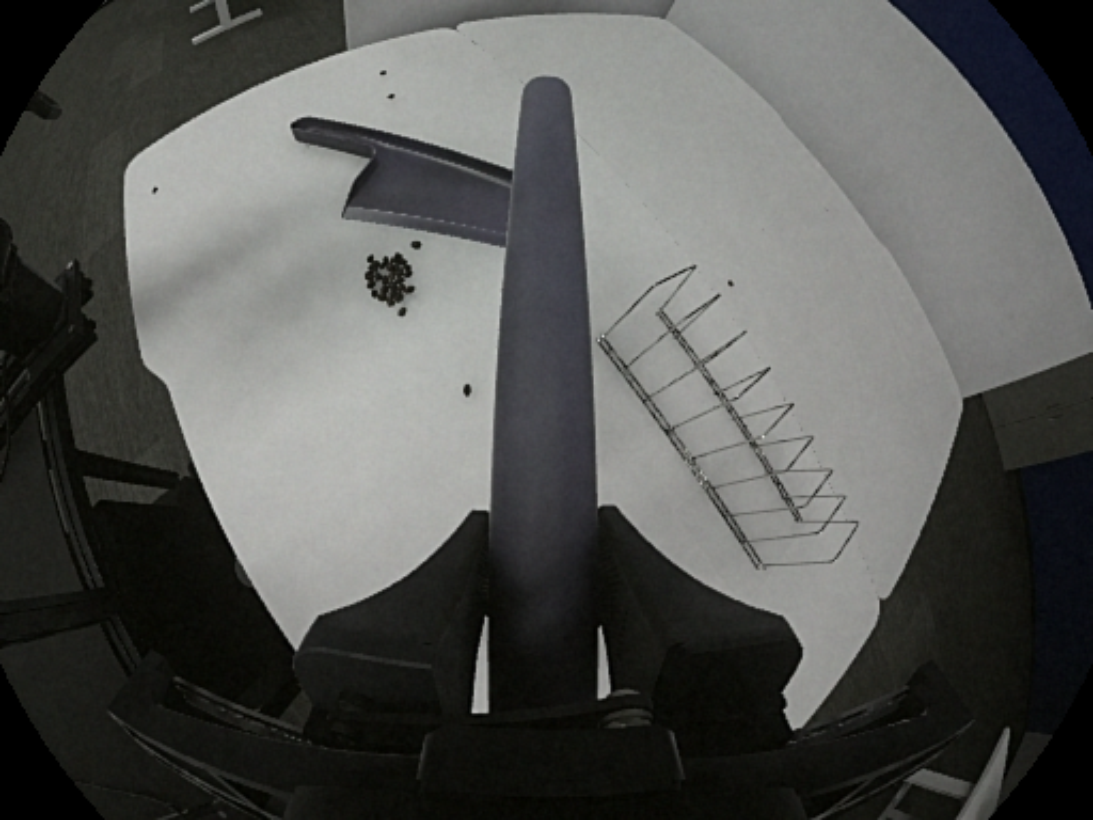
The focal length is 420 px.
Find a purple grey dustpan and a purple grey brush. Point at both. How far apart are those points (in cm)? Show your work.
Purple grey dustpan: at (402, 193), depth ≈ 38.9 cm
Purple grey brush: at (551, 513), depth ≈ 9.6 cm
Offset across the image ≈ 30.3 cm
Depth offset = 38.9 − 9.6 = 29.3 cm
Distance = √(offset across the image² + depth offset²) = √(30.3² + 29.3²) = 42.1 cm
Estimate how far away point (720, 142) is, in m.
0.560
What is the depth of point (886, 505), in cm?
46.6
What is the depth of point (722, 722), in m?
0.049
